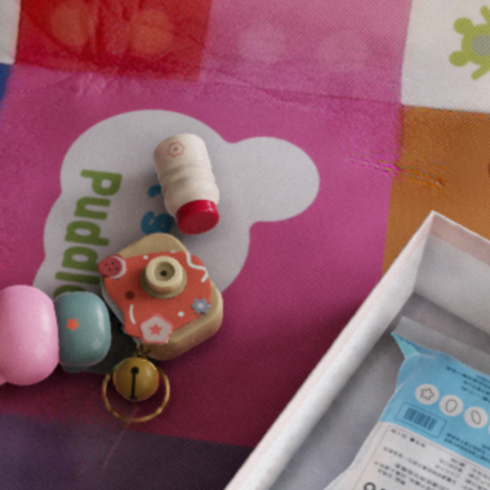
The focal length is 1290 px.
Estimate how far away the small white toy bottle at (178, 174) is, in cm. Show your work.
Real size ≈ 2.6 cm
Edges: (158, 180), (211, 165)
Apparent size = √((211 − 158)² + (180 − 165)²) = 55 px
Distance = focal length × real size / apparent size = 1290 × 2.6 / 55 = 61.0 cm
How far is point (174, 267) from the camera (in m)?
0.586
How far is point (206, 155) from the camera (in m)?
0.623
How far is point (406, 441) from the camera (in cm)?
51.5
